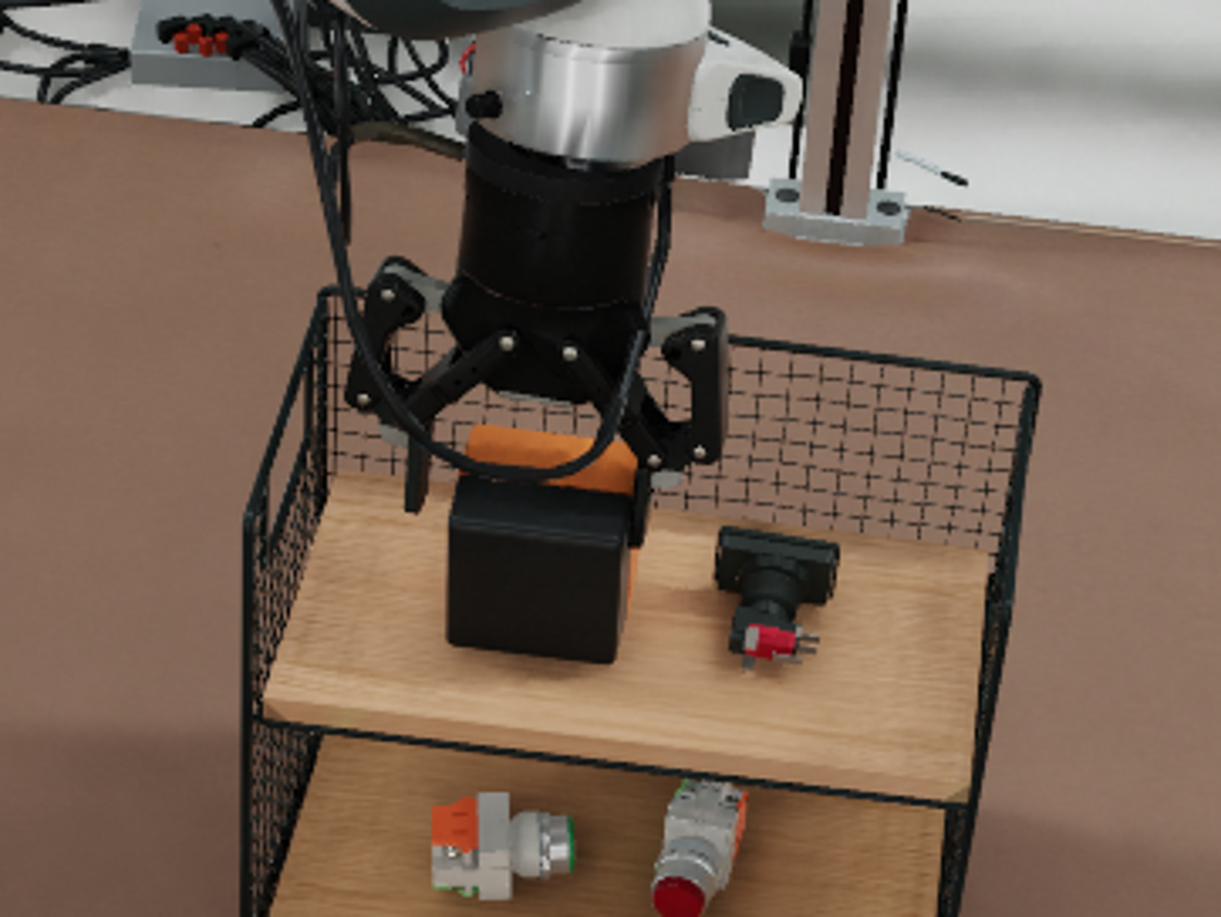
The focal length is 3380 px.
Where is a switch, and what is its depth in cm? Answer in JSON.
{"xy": [757, 561], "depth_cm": 142.7}
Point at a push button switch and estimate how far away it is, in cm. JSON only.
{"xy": [706, 837], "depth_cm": 149.5}
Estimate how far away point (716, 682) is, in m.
1.408
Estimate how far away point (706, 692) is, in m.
1.403
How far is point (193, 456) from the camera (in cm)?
173.2
